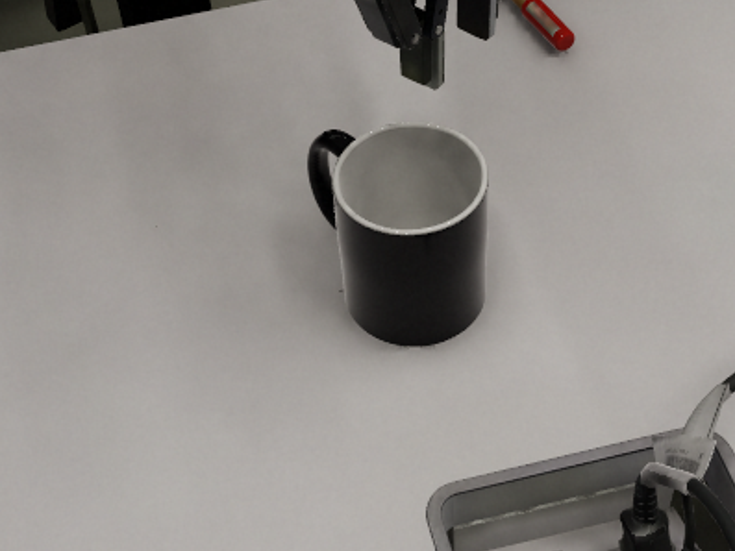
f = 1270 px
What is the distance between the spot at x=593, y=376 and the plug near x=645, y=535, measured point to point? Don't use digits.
Four inches
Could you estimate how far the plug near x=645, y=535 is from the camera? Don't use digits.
Twenty-six inches
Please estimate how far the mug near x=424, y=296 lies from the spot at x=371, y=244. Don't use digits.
Two inches
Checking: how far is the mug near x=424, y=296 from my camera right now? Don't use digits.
Twenty-seven inches
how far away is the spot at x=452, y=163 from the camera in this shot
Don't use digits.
Twenty-eight inches
